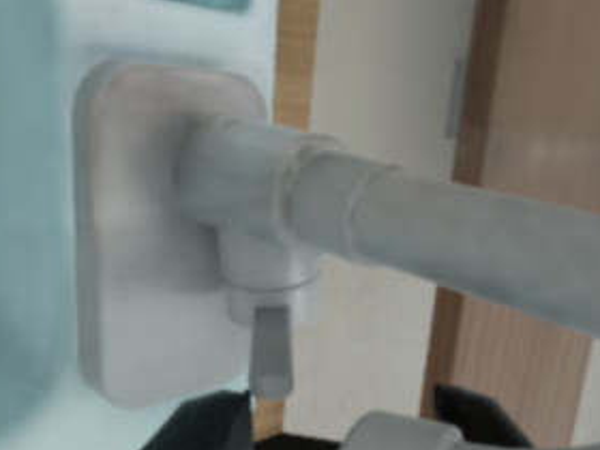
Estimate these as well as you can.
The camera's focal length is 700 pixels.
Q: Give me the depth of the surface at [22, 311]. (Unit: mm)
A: Approximately 197 millimetres.
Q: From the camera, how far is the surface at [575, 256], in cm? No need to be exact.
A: Around 11 centimetres.
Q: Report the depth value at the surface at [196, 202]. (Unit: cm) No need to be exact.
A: Approximately 17 centimetres.
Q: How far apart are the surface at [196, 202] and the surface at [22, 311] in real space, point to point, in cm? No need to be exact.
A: 6 centimetres
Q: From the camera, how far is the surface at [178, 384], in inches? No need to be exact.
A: It's roughly 8 inches from the lens.
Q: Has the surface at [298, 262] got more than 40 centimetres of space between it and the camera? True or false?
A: false
